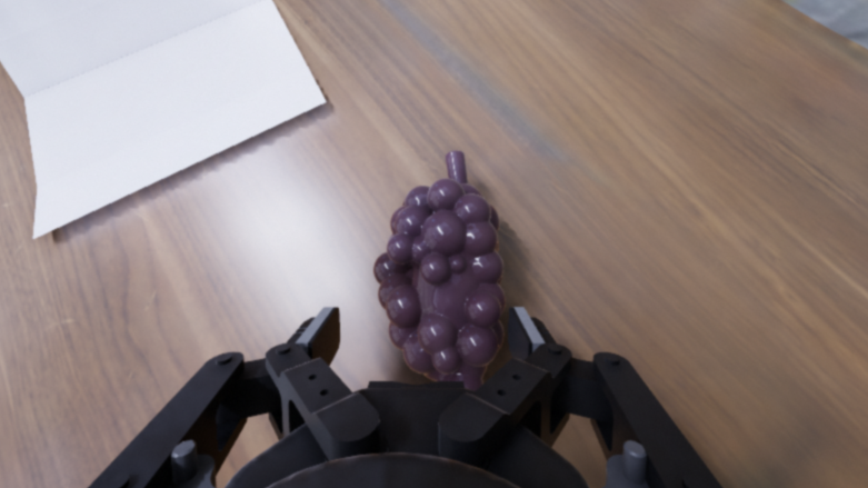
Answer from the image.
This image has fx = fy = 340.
Are the gripper fingertips closer than 30 cm to the surface at column 177, row 205? Reply YES or NO. YES
